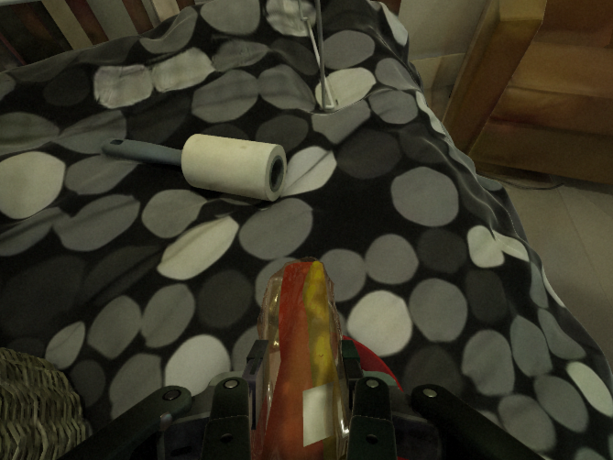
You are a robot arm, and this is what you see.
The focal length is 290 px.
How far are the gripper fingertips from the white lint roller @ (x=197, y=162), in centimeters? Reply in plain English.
Around 24.6 cm to the white lint roller @ (x=197, y=162).
